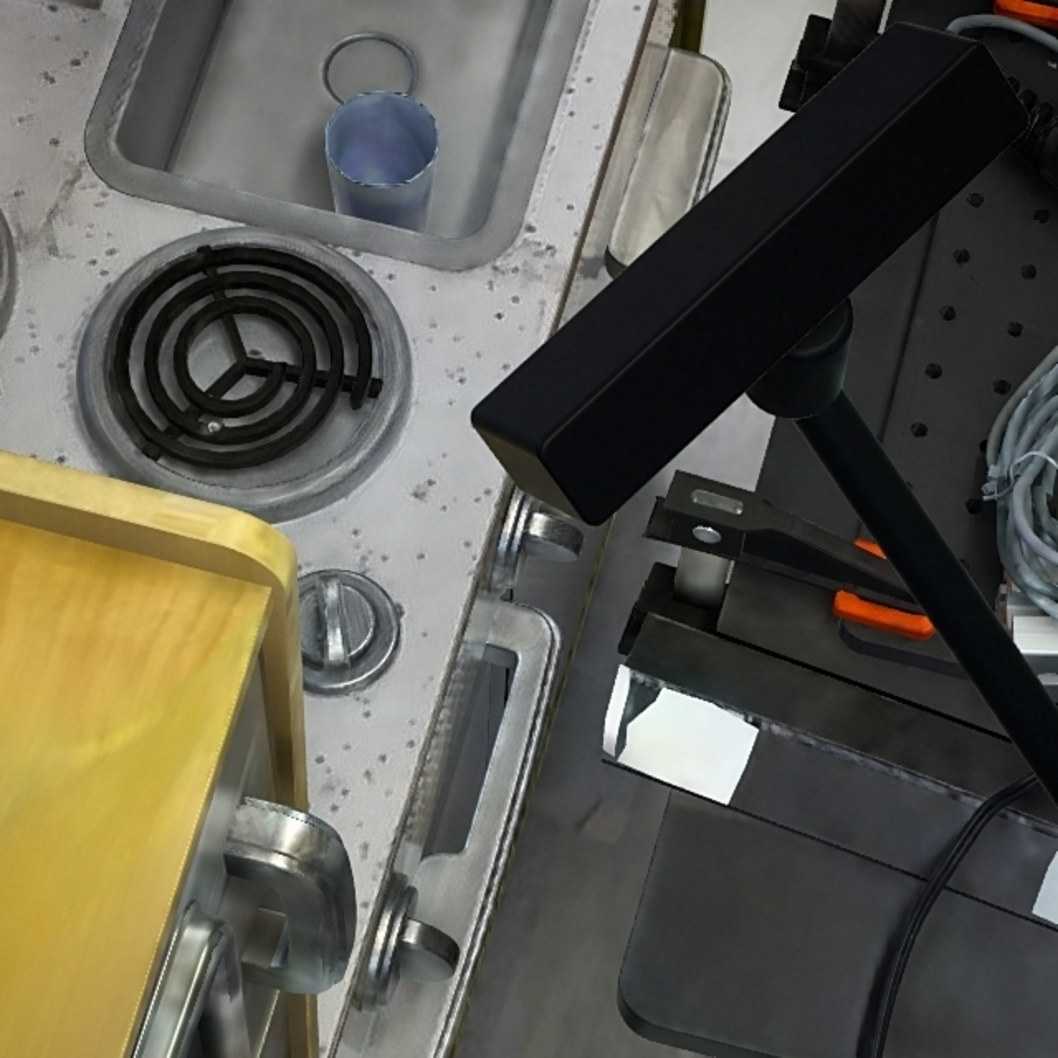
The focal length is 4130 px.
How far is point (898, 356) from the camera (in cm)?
150.9
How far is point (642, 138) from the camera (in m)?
1.872
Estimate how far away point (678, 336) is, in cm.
103.3
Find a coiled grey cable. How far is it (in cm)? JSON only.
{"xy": [1024, 428], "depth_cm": 144.6}
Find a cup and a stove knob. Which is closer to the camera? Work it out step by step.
Cup: at (367, 164), depth ≈ 176.7 cm
Stove knob: at (341, 633), depth ≈ 159.1 cm
Compare the depths: 159.1 < 176.7
Answer: stove knob
